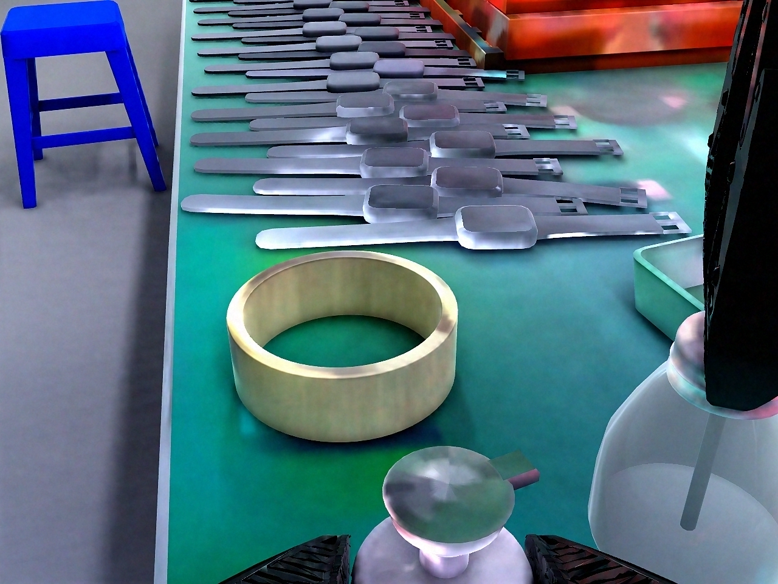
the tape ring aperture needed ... 9 cm.
